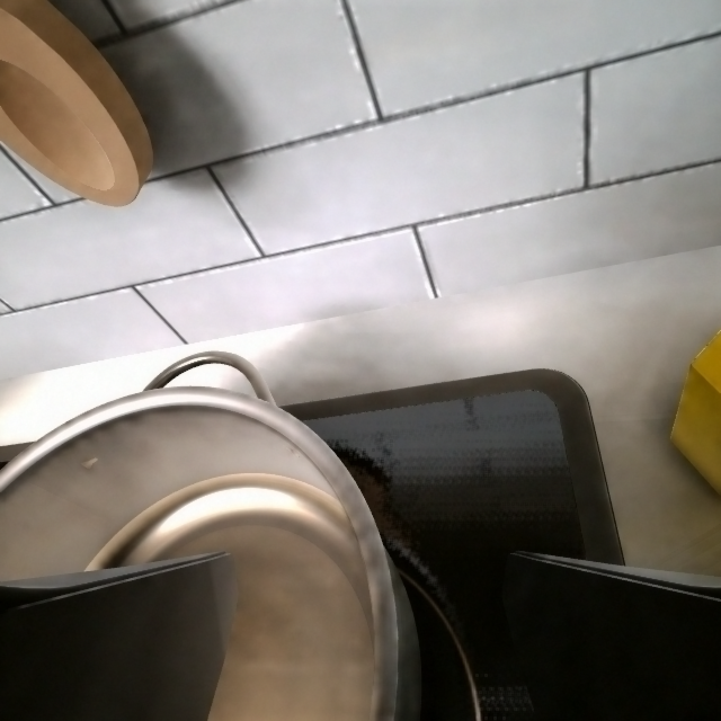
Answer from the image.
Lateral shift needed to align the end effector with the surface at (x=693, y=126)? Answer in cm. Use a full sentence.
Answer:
The side-to-side move that centers the gripper on the surface at (x=693, y=126) is 8.3 centimetres right.
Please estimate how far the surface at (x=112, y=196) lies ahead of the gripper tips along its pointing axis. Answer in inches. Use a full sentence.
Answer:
In the pointing direction, the distance still to close between the jaws and the surface at (x=112, y=196) is 2.4 inches.
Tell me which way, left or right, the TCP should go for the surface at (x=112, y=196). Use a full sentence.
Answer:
To grasp the surface at (x=112, y=196), the jaws have to slide left.
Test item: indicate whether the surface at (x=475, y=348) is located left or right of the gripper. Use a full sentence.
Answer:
To center on the surface at (x=475, y=348), the arm must translate right.
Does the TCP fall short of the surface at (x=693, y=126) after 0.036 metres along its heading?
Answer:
yes
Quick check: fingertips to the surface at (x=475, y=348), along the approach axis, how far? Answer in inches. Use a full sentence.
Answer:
The remaining forward travel before the fingers are even with the surface at (x=475, y=348) is 3.6 inches.
